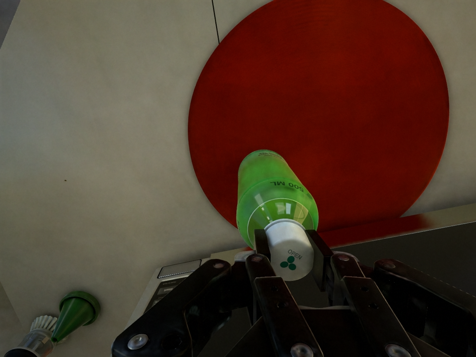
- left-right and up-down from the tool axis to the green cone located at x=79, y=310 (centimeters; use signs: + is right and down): [-30, 23]
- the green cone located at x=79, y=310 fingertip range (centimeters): 44
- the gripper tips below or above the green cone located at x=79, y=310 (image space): above
